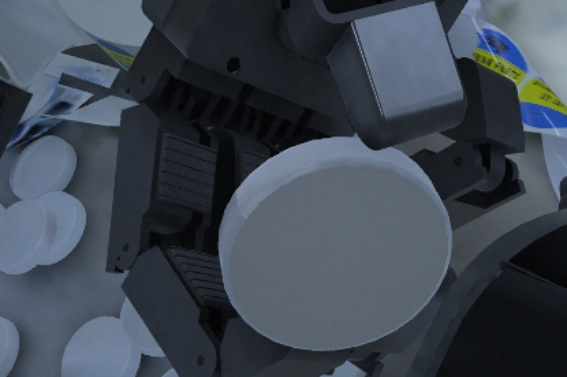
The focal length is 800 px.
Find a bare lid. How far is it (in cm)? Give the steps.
Location: (353, 252)
Edges: (228, 296), (437, 191)
Apparent size = sqrt((437 - 228)^2 + (296 - 191)^2) = 234 px
Actual size ≈ 5.0 cm
Distance = focal length * actual size / apparent size = 800 * 5.0 / 234 = 17.1 cm
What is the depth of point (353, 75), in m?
0.163
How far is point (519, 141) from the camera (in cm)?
24.9
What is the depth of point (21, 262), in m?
0.525
